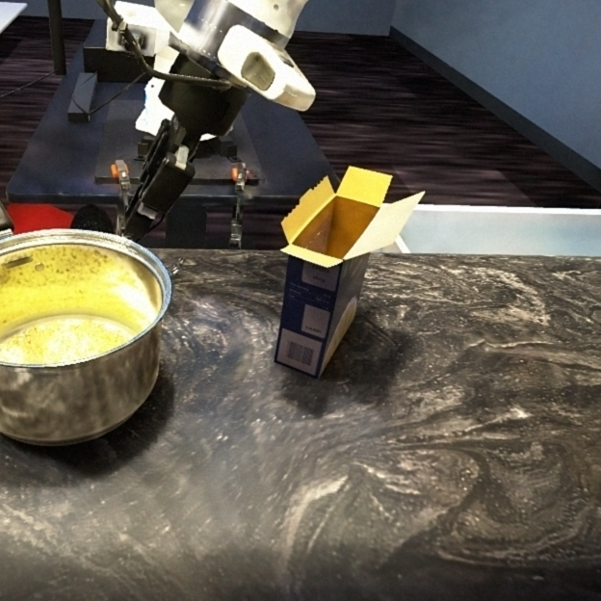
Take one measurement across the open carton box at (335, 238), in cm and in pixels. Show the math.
Real size ≈ 18.5 cm
Edge pixels: (276, 343), (373, 171)
Apparent size = √((373 - 276)² + (343 - 171)²) = 197 px
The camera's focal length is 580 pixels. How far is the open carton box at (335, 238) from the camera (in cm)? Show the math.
Depth = focal length · real size / apparent size = 580 · 18.5 / 197 = 54.5 cm
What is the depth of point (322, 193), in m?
0.525
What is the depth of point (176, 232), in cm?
116.1
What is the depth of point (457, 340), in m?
0.583
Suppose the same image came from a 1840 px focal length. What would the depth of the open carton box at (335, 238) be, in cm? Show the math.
Depth = focal length · real size / apparent size = 1840 · 18.5 / 197 = 172.8 cm
